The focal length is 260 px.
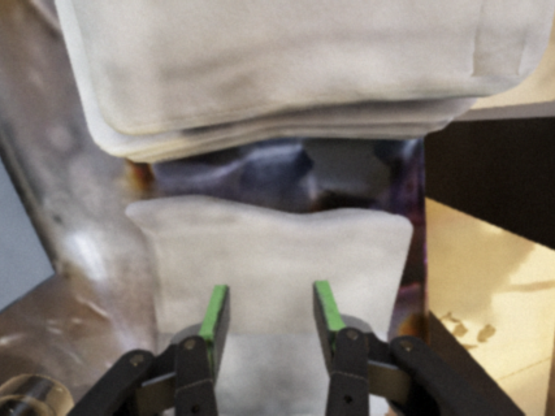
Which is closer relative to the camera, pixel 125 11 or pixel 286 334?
pixel 125 11

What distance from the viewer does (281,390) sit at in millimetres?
176

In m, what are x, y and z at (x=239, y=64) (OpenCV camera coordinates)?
(-0.013, -0.050, 0.091)

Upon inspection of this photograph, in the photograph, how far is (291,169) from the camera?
186 millimetres

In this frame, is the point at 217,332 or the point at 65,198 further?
the point at 65,198

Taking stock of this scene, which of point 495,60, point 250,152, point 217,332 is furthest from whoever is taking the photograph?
point 250,152

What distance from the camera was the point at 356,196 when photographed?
19.4cm

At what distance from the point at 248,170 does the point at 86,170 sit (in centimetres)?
11.2

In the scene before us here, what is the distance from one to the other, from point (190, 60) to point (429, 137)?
1.517ft

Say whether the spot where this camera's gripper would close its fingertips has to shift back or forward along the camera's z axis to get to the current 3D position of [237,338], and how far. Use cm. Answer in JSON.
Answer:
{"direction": "forward", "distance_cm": 3.4}

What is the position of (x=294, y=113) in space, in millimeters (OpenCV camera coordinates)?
(8, -44, 124)

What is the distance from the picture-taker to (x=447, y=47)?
8.6 cm

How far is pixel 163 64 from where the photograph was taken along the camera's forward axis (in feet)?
0.30

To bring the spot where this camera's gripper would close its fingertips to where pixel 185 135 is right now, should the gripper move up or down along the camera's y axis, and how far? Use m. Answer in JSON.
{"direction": "up", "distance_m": 0.086}

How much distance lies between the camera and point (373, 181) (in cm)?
19.1

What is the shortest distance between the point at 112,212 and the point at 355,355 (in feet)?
0.60

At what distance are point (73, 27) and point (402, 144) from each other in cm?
18.9

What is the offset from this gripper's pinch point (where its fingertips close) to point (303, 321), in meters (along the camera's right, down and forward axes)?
(0.022, 0.028, 0.033)

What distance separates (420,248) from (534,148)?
0.633 ft

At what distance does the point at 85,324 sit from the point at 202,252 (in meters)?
0.14

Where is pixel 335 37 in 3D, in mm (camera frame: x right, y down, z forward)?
(19, -56, 87)

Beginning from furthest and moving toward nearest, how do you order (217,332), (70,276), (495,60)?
(70,276) > (217,332) > (495,60)

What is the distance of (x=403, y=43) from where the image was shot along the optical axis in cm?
8.7

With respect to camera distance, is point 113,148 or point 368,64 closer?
point 368,64

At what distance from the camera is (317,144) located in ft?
0.60

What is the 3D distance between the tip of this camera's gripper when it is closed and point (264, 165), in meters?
0.09

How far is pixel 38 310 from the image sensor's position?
0.21 m
